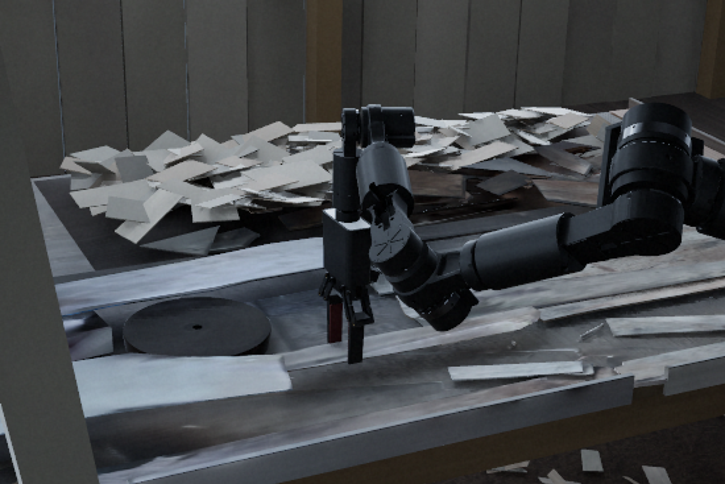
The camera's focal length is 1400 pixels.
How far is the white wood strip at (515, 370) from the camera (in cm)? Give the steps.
Actual size ~ 21.1 cm
Edge pixels: (449, 374), (582, 367)
Apparent size = sqrt((582 - 449)**2 + (374 - 367)**2) = 133 px
Depth = focal length * actual size / apparent size = 1400 * 21.1 / 133 = 222.1 cm
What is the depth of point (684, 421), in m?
2.300
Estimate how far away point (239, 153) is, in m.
2.883
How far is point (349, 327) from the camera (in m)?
2.140
